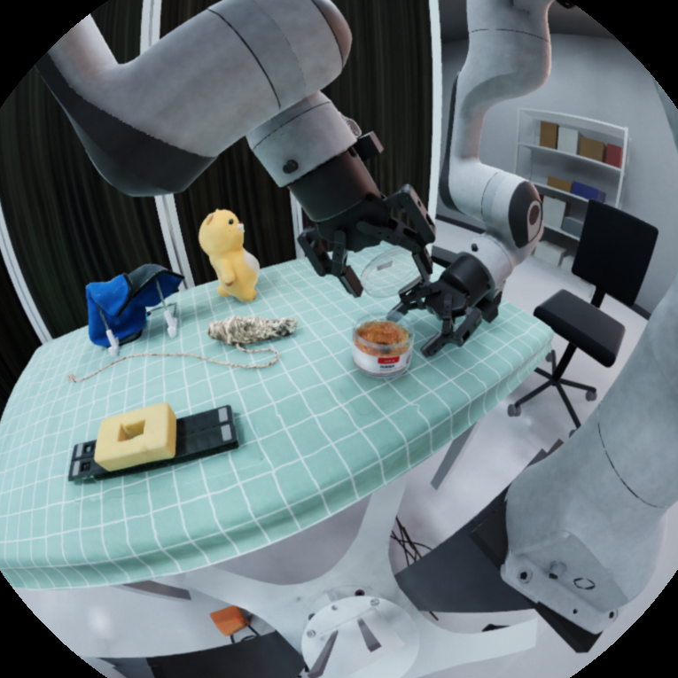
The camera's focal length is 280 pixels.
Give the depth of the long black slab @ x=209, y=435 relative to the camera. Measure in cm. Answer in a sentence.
Its depth is about 29.5 cm.
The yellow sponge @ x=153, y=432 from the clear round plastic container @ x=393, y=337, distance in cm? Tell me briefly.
Around 33.7 cm.
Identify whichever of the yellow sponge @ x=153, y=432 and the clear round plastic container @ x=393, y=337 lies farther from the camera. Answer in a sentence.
The clear round plastic container is deeper.
